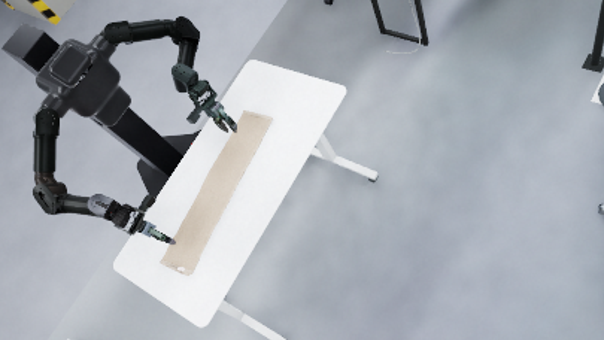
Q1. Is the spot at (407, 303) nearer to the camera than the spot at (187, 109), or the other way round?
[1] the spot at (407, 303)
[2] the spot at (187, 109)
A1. 1

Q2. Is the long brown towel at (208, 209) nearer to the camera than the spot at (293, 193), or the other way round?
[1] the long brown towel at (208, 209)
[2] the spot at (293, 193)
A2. 1

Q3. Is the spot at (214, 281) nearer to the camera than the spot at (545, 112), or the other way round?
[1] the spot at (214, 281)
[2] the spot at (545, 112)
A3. 1

